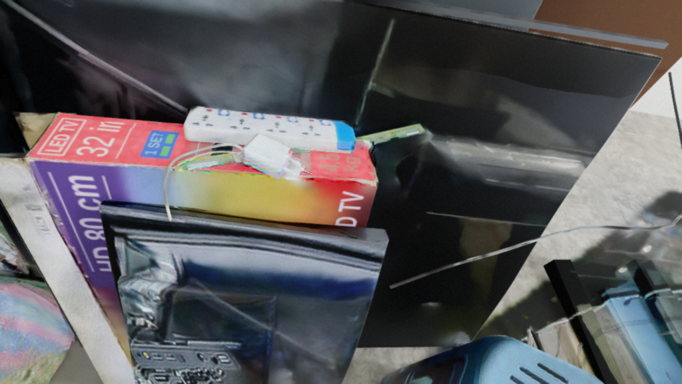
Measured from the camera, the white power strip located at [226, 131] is 555 millimeters away.
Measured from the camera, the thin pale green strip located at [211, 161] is 532 millimeters away.
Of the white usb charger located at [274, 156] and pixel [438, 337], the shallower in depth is the white usb charger located at [274, 156].
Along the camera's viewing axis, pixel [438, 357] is 790 millimeters out.
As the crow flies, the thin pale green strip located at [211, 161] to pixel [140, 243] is 173 millimeters.
